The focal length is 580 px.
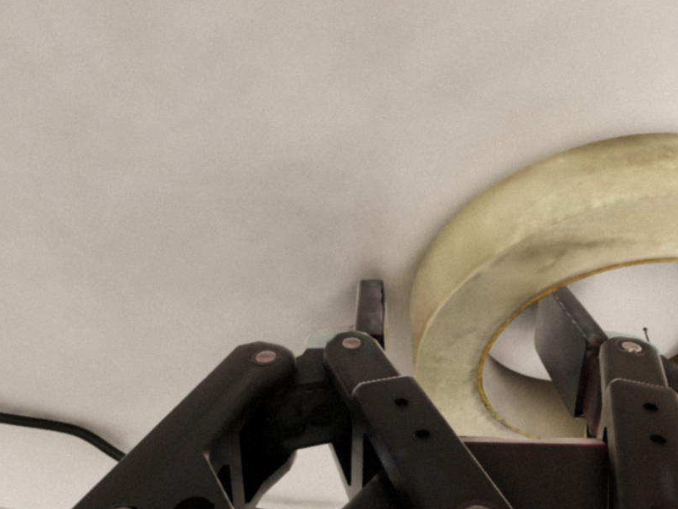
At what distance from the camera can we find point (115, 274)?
0.567ft

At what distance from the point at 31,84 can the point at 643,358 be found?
0.146 meters

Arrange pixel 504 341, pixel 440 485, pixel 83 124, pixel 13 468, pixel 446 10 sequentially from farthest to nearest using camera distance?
pixel 13 468 → pixel 504 341 → pixel 83 124 → pixel 446 10 → pixel 440 485

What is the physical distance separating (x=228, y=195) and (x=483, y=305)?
0.232ft

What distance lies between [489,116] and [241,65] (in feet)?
0.188

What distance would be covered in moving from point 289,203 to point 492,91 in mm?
58

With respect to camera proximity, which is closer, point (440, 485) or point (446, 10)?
point (440, 485)

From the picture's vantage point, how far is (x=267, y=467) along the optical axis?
0.122 m

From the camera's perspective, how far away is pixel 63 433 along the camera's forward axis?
0.231 m

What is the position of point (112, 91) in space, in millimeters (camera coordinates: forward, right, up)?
(135, -51, 37)

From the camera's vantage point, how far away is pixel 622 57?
12.3 cm

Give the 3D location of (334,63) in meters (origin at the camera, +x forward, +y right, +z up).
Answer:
(0.127, -0.001, 0.042)

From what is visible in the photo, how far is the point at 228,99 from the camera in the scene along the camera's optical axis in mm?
134

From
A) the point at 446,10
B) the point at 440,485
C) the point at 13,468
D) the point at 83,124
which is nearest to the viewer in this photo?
the point at 440,485

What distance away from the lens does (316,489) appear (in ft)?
0.834

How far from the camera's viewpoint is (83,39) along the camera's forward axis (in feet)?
0.417

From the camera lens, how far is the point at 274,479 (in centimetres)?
12.2

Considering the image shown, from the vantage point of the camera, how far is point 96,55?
129 mm

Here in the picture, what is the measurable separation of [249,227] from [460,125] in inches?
2.45

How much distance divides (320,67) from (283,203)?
1.52 inches

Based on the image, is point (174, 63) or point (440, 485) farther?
point (174, 63)

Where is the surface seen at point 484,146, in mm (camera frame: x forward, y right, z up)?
(139, 35, 26)
